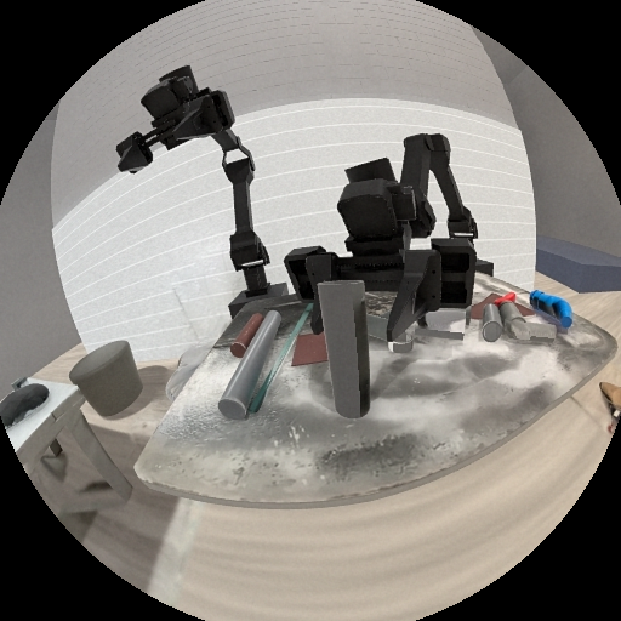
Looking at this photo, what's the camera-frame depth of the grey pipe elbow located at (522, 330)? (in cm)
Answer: 17.0
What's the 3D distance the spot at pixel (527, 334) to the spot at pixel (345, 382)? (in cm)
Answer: 21.6
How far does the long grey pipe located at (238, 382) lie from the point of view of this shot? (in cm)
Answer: 18.5
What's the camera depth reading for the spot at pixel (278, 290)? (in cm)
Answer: 58.2
